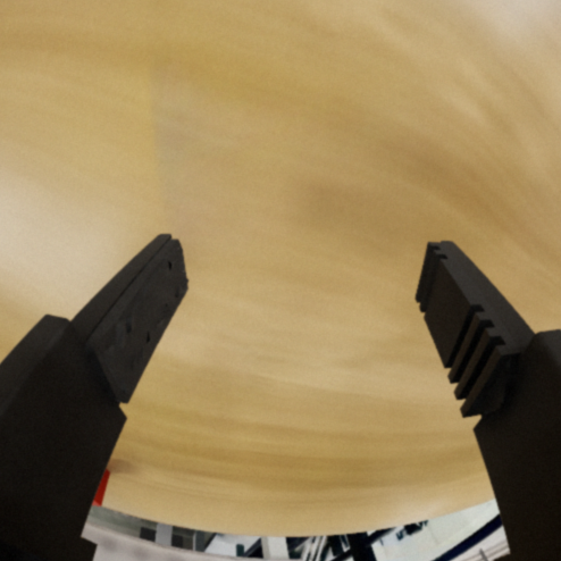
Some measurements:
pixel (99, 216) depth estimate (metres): 0.105
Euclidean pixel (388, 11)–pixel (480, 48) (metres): 0.049
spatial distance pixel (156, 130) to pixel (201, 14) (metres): 0.047
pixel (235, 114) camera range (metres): 0.096
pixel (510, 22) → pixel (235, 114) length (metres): 0.147
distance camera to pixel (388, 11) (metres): 0.082
